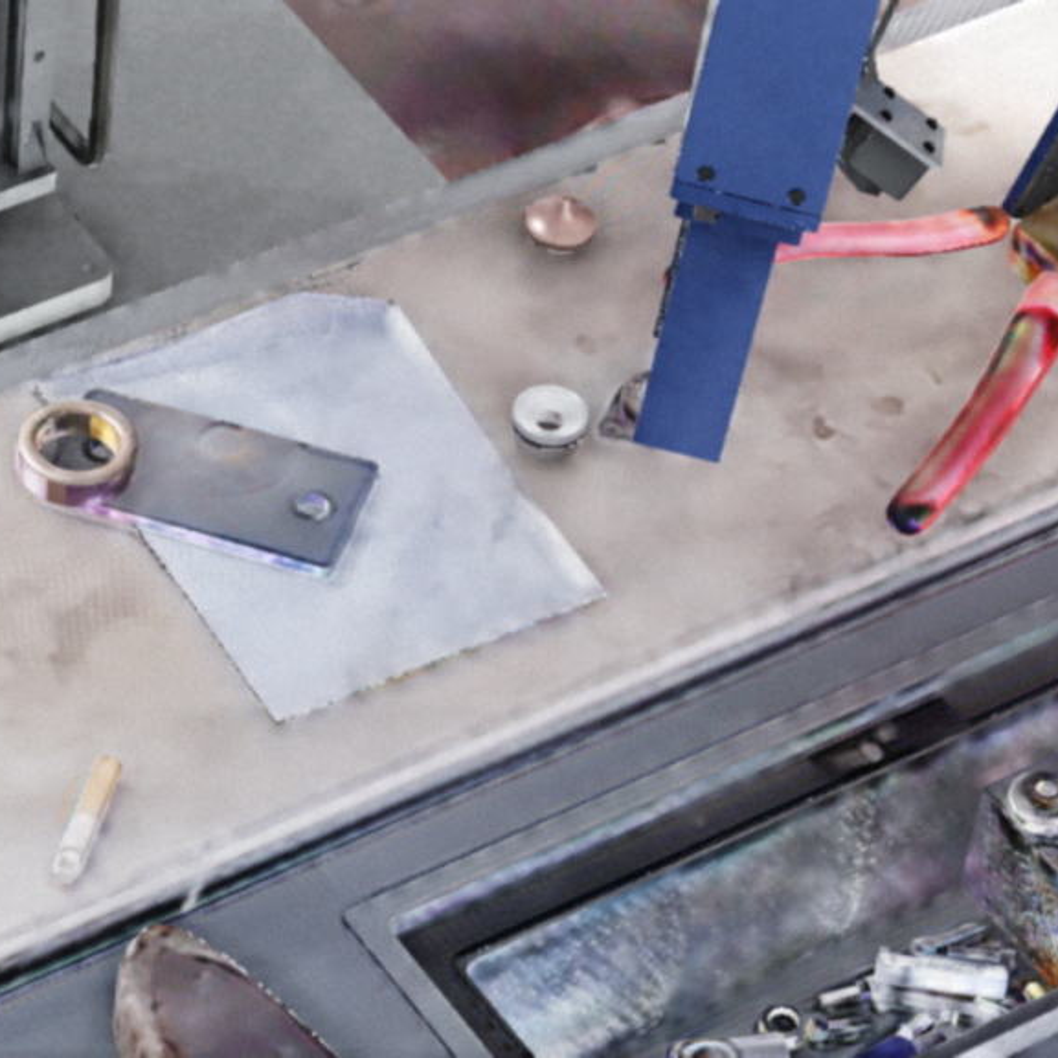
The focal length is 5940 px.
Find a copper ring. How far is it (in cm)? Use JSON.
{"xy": [43, 480], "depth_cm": 190.9}
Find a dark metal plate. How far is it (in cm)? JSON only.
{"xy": [173, 485], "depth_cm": 192.9}
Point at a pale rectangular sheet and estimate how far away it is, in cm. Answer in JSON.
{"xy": [416, 544], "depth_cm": 193.2}
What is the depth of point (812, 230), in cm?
168.8
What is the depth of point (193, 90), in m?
2.76
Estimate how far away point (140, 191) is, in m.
2.71
